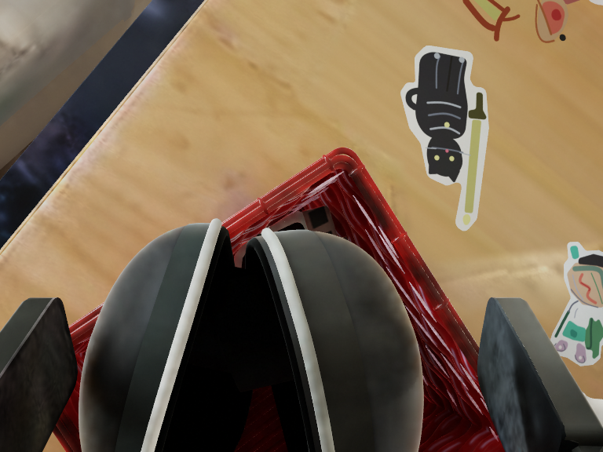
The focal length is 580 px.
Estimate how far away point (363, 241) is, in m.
0.231
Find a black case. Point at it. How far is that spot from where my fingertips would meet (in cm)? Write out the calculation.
Where the fingertips would meet: pixel (280, 303), depth ≈ 13.2 cm
Black case: pixel (340, 327), depth ≈ 10.9 cm
Forward = object depth - fingertip depth = 10.9 - 13.2 = -2.3 cm
Right of the fingertips ≈ 1.2 cm
Down from the fingertips ≈ 0.2 cm
Straight-line distance = sqrt(forward^2 + right^2 + down^2) = sqrt((-2.3)^2 + 1.2^2 + 0.2^2) = 2.6 cm
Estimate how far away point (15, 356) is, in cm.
9.7
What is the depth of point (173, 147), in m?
0.275
